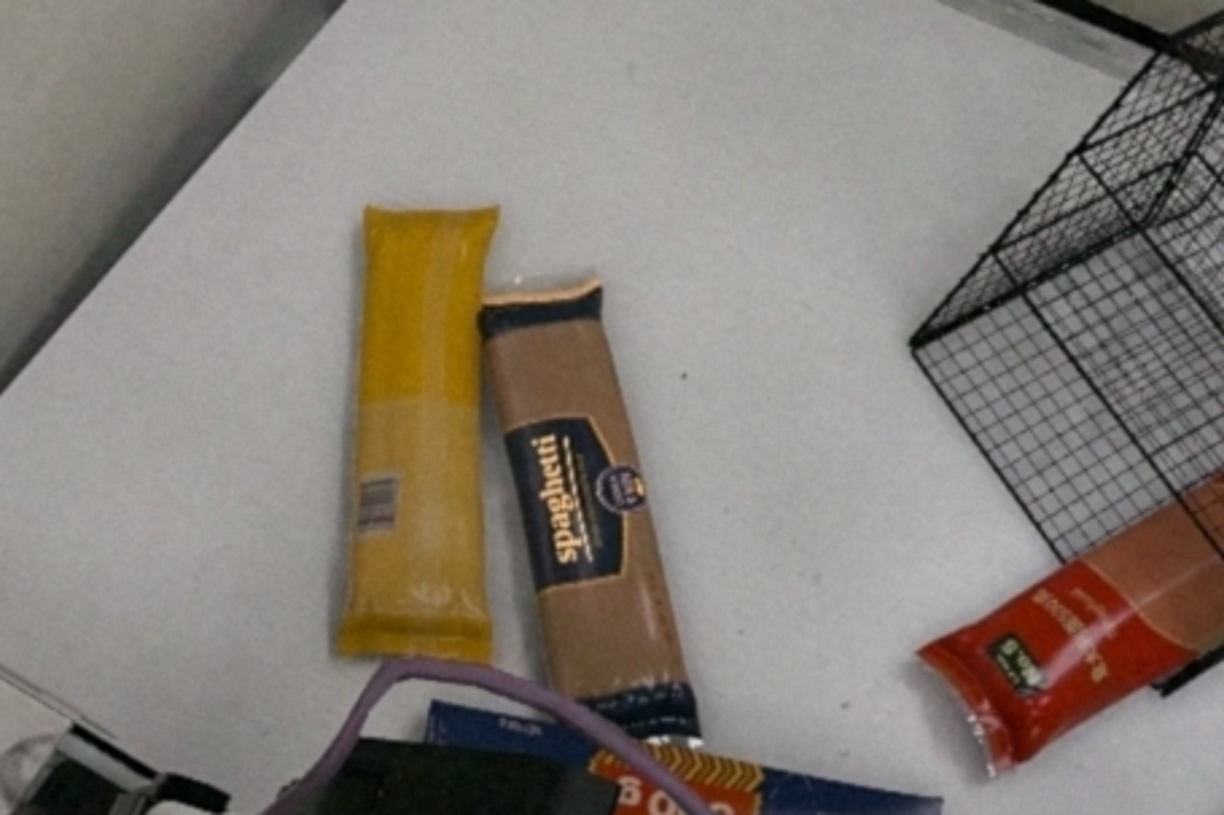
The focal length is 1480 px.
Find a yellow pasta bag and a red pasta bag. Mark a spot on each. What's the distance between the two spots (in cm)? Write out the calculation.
Yellow pasta bag: at (410, 329), depth ≈ 89.1 cm
Red pasta bag: at (1179, 595), depth ≈ 82.4 cm
Offset in the image plane ≈ 46.4 cm
Depth offset = 89.1 - 82.4 = 6.7 cm
Straight-line distance = sqrt(offset in the image plane^2 + depth offset^2) = sqrt(46.4^2 + 6.7^2) = 46.9 cm
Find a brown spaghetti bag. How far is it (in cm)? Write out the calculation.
Position in the image: (574, 501)
Edges: (522, 531), (647, 502)
Size in the image = sqrt((647 - 522)^2 + (531 - 502)^2) = 128 px
Physical size ≈ 7.4 cm
Depth = focal length * physical size / size in the image = 1480 * 7.4 / 128 = 85.6 cm
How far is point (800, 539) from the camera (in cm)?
87.2
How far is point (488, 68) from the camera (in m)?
1.030
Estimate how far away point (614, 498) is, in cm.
85.1
